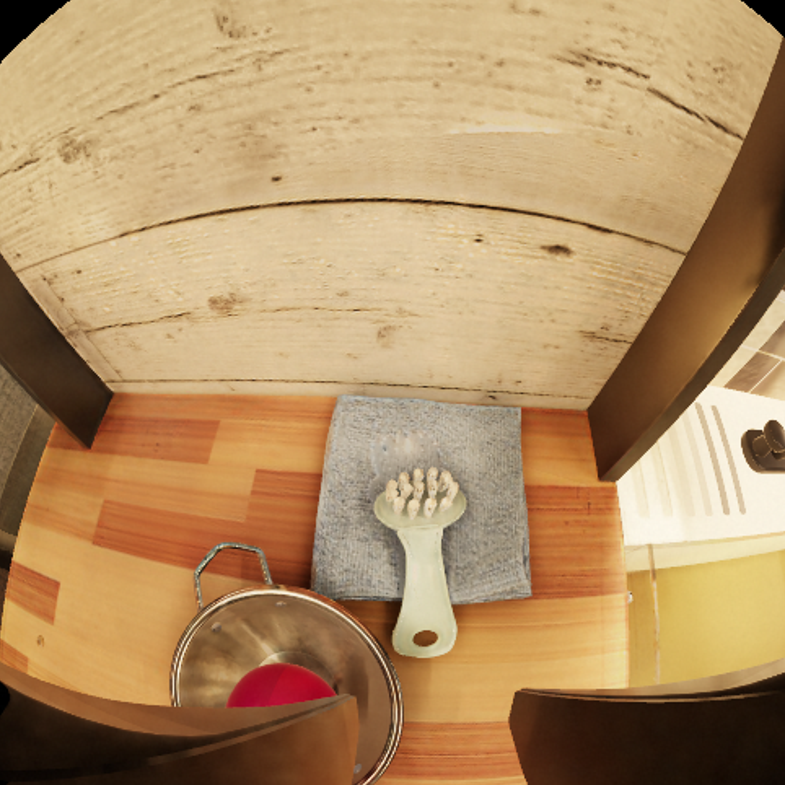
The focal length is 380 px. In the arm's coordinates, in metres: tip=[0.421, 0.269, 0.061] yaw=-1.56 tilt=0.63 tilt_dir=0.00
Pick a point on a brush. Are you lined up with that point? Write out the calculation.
Brush: pixel (424, 578)
Spot straight below the gripper: (419, 668)
Offset right in the picture ~ 0.001 m
Offset up in the picture ~ 0.040 m
Picture right, in the arm's axes = (cos(yaw), sin(yaw)) = (cos(-1.56), sin(-1.56)) = (0.011, -1.000)
Picture up, in the arm's axes = (-sin(yaw), cos(yaw)) = (1.000, 0.011)
Move = offset right * picture right + offset up * picture up = 0.001 * (0.011, -1.000) + 0.040 * (1.000, 0.011) = (0.040, -0.001) m
Target = tip + move = (0.421, 0.269) + (0.040, -0.001) = (0.461, 0.268) m
Distance to move = sqrt(0.040**2 + (-0.001)**2) = 0.040 m
Lined up (within 0.02 m)? 0.040 >= 0.02, so no
